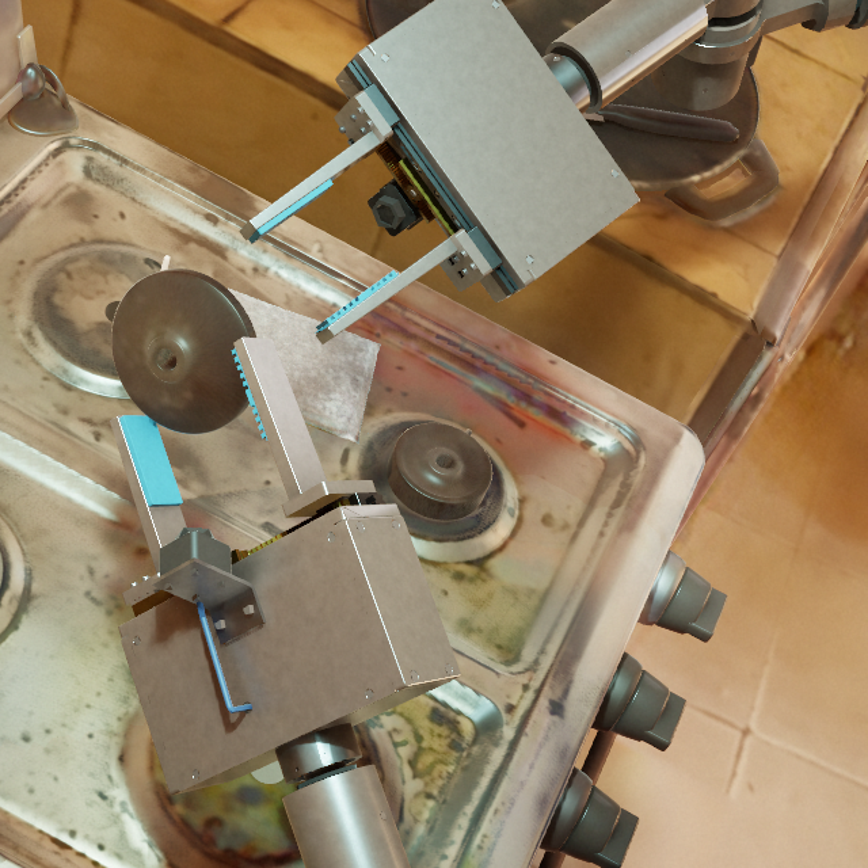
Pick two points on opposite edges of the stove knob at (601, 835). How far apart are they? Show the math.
Physical size ≈ 3.8 cm
Endpoints: (588, 862), (618, 803)
Apparent size = √((618 - 588)² + (862 - 803)²) = 66 px
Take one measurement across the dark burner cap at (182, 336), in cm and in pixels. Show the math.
Physical size ≈ 8.0 cm
Endpoints: (173, 431), (190, 270)
Apparent size = √((190 - 173)² + (431 - 270)²) = 162 px
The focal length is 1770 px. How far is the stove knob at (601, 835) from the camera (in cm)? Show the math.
Distance from the camera = focal length · physical size / apparent size = 1770 · 3.8 / 66 = 101.9 cm
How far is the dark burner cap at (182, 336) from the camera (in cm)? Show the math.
Distance from the camera = focal length · physical size / apparent size = 1770 · 8.0 / 162 = 87.4 cm
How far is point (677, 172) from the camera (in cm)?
130.9
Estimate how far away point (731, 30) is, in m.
0.98
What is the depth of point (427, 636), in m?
0.77
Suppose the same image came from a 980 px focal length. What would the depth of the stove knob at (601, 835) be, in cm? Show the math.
Distance from the camera = focal length · physical size / apparent size = 980 · 3.8 / 66 = 56.4 cm
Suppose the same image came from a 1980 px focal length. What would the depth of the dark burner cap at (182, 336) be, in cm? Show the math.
Distance from the camera = focal length · physical size / apparent size = 1980 · 8.0 / 162 = 97.8 cm
